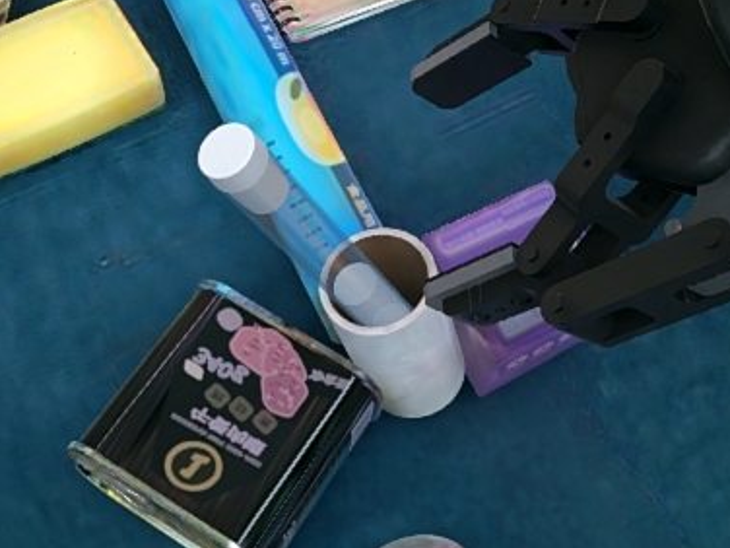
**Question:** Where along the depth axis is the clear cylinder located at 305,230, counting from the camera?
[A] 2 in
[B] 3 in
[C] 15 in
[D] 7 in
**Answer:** C

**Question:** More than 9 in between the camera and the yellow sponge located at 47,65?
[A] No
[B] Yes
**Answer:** B

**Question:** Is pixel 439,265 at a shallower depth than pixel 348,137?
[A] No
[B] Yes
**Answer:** B

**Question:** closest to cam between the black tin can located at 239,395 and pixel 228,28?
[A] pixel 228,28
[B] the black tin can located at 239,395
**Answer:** B

